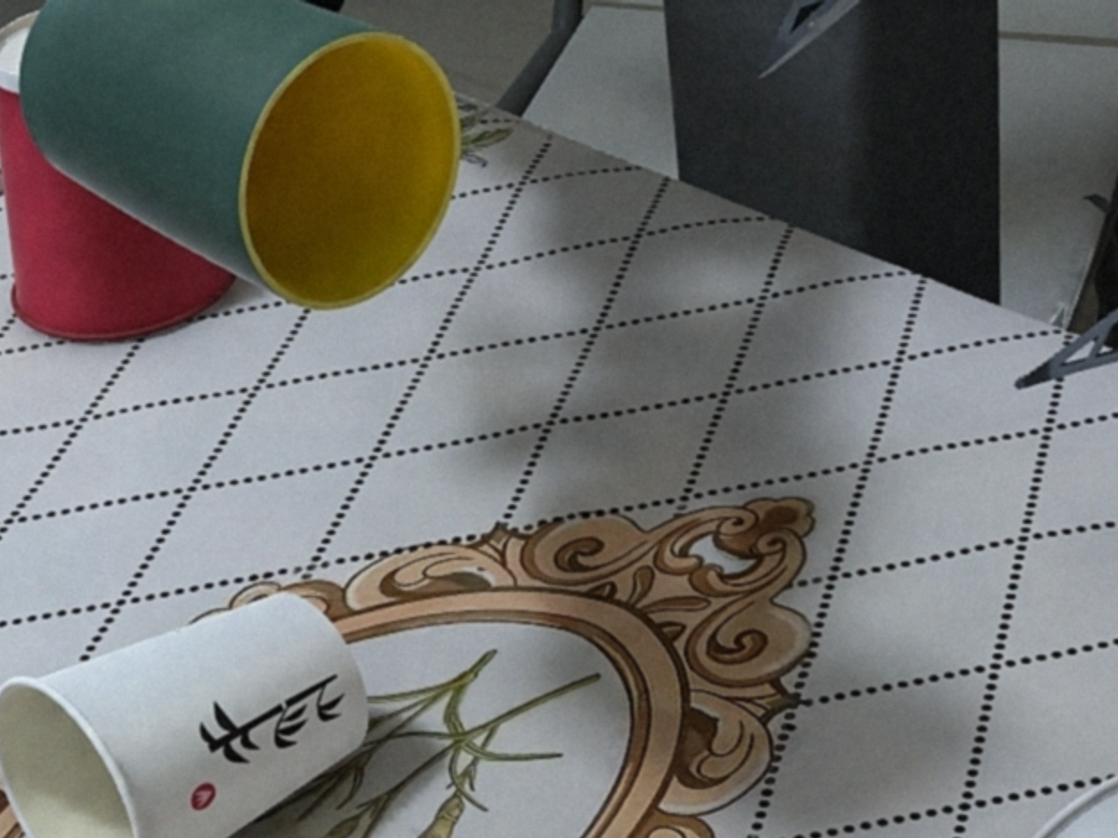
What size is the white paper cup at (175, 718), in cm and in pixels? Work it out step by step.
Physical size ≈ 10.7 cm
Edges: (23, 831), (321, 612)
Apparent size = √((321 − 23)² + (831 − 612)²) = 370 px
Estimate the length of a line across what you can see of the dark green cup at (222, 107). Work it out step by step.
Physical size ≈ 11.8 cm
Edges: (37, 15), (442, 217)
Apparent size = √((442 − 37)² + (217 − 15)²) = 453 px
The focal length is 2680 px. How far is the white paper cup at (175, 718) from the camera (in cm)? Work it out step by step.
Distance from the camera = focal length × physical size ÷ apparent size = 2680 × 10.7 ÷ 370 = 77.5 cm
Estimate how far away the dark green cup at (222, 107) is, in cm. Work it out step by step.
Distance from the camera = focal length × physical size ÷ apparent size = 2680 × 11.8 ÷ 453 = 69.8 cm
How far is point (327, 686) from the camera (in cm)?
77.4
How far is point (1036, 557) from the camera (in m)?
0.860
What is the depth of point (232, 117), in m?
0.643
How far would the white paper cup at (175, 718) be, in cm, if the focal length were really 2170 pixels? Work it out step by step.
Distance from the camera = focal length × physical size ÷ apparent size = 2170 × 10.7 ÷ 370 = 62.8 cm
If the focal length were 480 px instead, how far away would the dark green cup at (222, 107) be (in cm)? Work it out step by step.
Distance from the camera = focal length × physical size ÷ apparent size = 480 × 11.8 ÷ 453 = 12.5 cm
